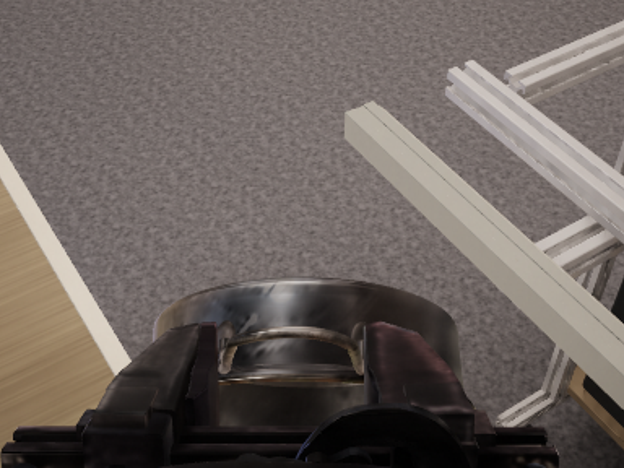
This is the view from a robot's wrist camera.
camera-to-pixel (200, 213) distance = 1.29 meters.
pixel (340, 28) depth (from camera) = 1.62 meters.
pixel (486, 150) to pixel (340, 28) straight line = 0.41 meters.
